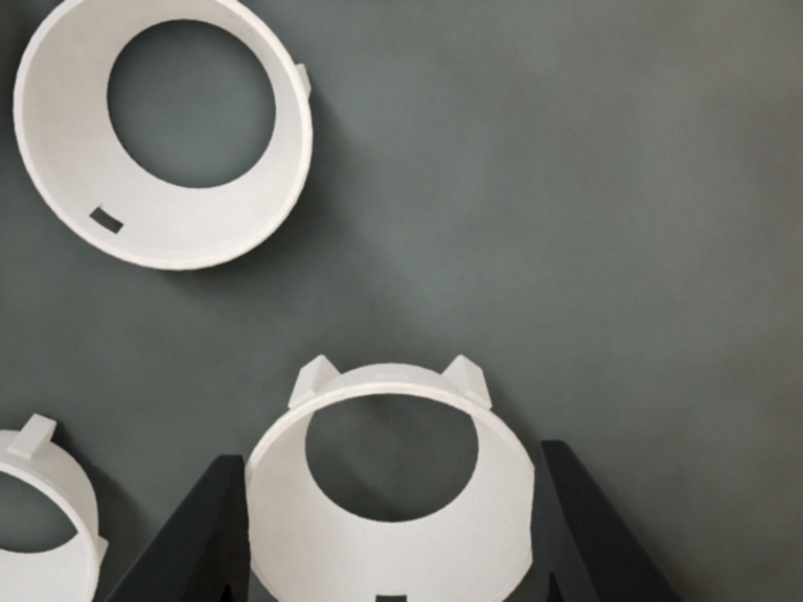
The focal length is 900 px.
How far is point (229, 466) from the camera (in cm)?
10.5
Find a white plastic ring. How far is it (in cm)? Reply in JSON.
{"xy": [284, 515], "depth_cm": 12.4}
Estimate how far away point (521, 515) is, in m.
0.117
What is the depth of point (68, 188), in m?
0.124
